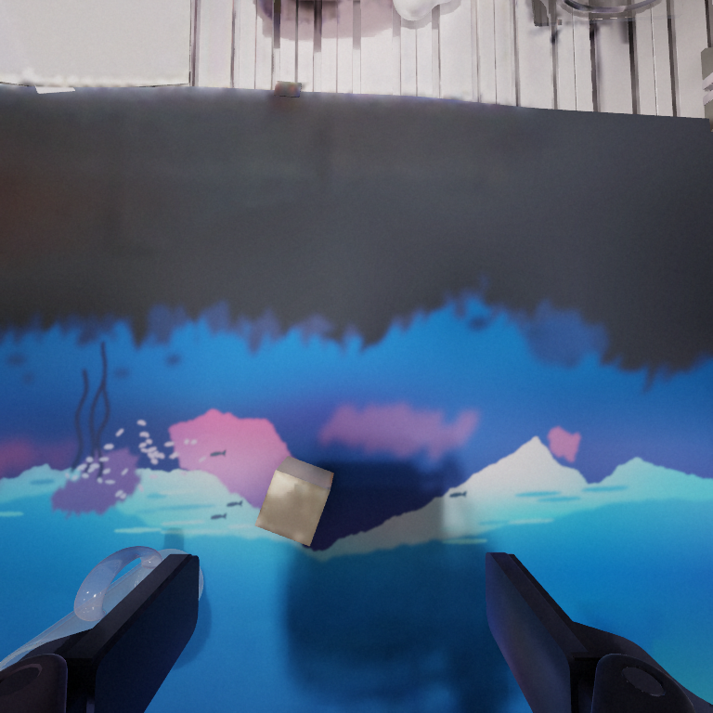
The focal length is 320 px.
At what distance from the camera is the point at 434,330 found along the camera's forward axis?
0.34 m

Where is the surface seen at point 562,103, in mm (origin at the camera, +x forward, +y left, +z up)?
(358, -230, 283)

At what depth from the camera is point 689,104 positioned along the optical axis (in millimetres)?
360

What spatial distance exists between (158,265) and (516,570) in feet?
1.27

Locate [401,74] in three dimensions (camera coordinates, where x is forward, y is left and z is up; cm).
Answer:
(35.8, -5.0, 31.5)

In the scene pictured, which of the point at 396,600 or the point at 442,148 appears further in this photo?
the point at 442,148

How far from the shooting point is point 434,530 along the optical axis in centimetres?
32.5

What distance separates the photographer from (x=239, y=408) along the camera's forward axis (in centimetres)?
33.0

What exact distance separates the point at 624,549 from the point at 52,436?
1.949 feet

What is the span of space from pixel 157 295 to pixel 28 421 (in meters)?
0.18

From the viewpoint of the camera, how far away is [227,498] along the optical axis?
1.066 ft

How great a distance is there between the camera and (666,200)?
348mm

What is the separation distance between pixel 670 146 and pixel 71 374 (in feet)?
2.25

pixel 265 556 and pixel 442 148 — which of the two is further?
pixel 442 148

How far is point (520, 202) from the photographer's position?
34.6 cm

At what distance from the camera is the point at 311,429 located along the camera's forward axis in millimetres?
330

